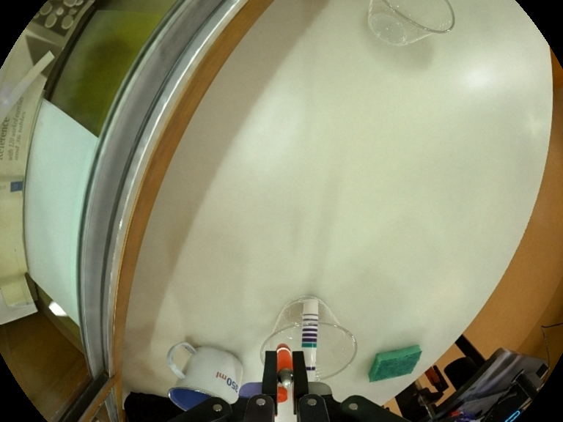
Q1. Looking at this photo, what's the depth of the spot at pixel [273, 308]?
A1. Around 249 millimetres.

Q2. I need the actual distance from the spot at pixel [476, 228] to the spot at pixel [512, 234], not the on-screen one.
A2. Around 124 millimetres.

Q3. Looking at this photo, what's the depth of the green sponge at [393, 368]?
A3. Around 250 millimetres.

